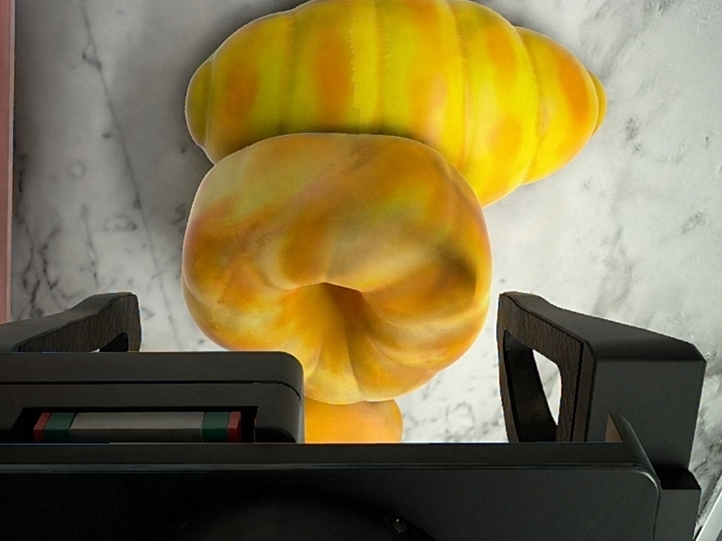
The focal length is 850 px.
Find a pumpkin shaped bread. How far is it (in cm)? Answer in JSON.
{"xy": [394, 252], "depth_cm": 21.8}
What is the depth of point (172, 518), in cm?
11.6
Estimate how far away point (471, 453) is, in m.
0.116
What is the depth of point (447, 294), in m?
0.226
